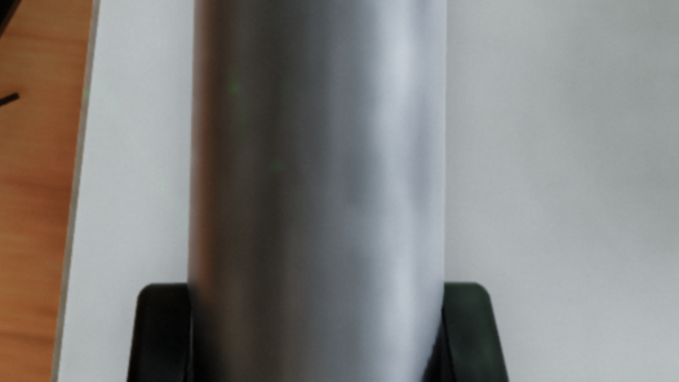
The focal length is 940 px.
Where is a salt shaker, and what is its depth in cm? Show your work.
Pixel: (315, 213)
Edges: (189, 158), (445, 160)
Apparent size = sqrt((445 - 189)^2 + (160 - 158)^2) = 256 px
Real size: about 3.0 cm
Distance = focal length * real size / apparent size = 940 * 3.0 / 256 = 11.0 cm
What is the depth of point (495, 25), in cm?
15.3
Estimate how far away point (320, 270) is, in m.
0.101
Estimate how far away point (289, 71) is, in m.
0.103
